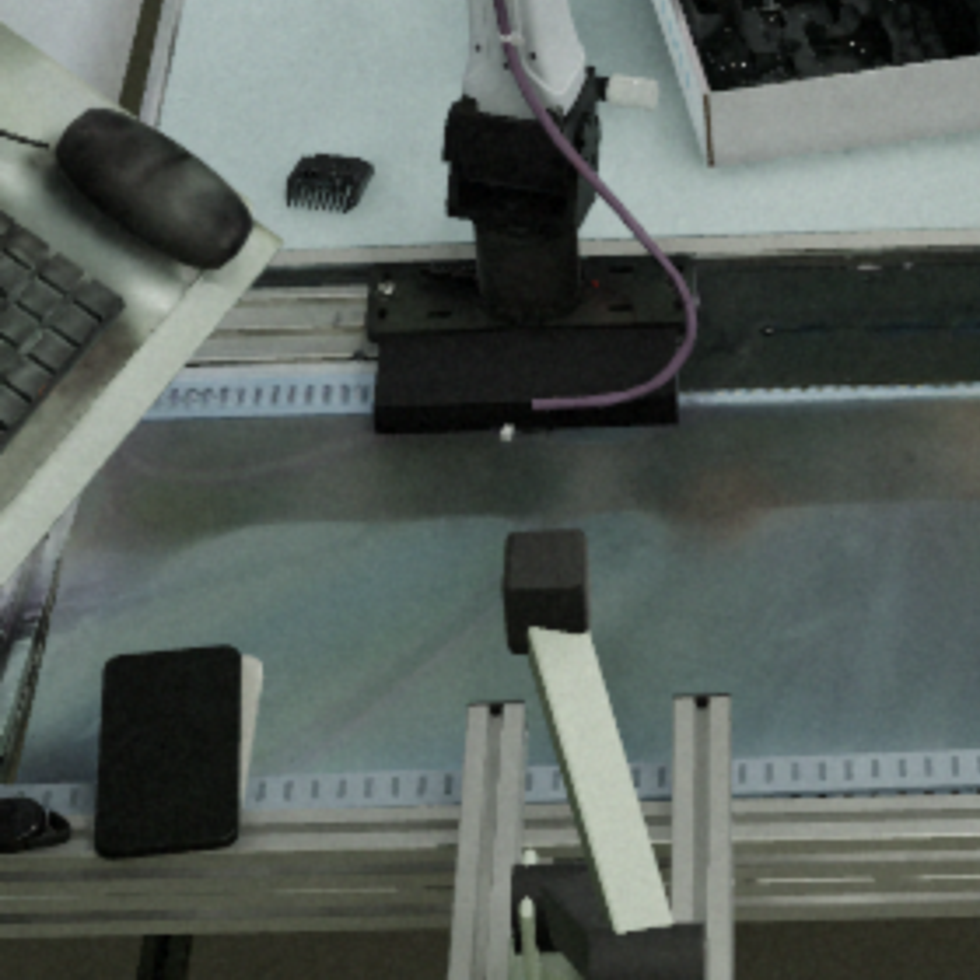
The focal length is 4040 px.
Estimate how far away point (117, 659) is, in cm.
217.4
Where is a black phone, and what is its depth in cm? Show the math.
Location: (180, 722)
Endpoints: (98, 752), (241, 752)
Apparent size = 241 - 98 = 143 px
Actual size ≈ 7.5 cm
Depth = focal length × actual size / apparent size = 4040 × 7.5 / 143 = 211.9 cm
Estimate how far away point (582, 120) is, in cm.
240.5
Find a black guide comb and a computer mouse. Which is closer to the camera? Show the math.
Black guide comb: at (337, 173), depth ≈ 260.0 cm
Computer mouse: at (145, 173), depth ≈ 196.9 cm
Comparison: 196.9 < 260.0
Closer to the camera: computer mouse
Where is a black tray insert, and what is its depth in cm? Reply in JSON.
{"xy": [824, 19], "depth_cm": 272.3}
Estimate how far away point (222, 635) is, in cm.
225.7
